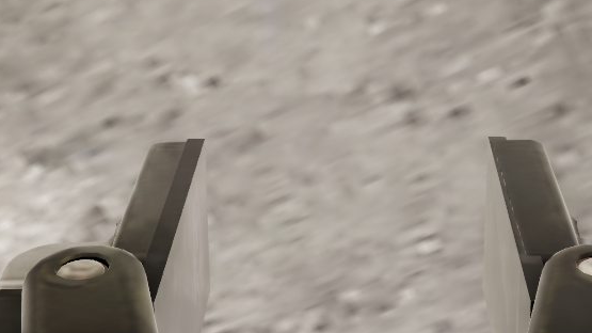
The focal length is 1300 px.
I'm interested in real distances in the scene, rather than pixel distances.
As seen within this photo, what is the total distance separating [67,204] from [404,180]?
67 millimetres

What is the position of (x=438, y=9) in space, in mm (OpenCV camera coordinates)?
(26, -29, 238)

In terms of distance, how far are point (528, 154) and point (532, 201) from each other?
1.5cm

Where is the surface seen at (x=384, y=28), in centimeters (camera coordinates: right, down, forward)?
(1.6, -2.6, 24.0)

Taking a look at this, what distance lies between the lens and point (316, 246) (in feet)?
0.865

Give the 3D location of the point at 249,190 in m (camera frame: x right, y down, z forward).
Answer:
(-0.009, 0.005, 0.258)

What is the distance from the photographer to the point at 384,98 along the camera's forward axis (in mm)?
247

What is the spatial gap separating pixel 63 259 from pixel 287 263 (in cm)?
13.7

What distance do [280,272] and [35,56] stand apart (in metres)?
0.066

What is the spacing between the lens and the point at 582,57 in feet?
0.792

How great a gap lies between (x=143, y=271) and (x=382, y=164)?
0.422 ft

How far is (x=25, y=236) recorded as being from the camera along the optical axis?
0.265m

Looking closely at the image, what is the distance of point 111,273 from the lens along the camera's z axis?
128 millimetres

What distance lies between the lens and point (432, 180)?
0.838 feet

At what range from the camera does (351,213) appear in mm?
260

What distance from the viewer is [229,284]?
10.58 inches

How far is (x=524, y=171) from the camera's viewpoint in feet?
0.515

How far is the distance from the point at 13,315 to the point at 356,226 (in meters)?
0.134

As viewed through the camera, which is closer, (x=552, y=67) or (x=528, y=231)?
(x=528, y=231)
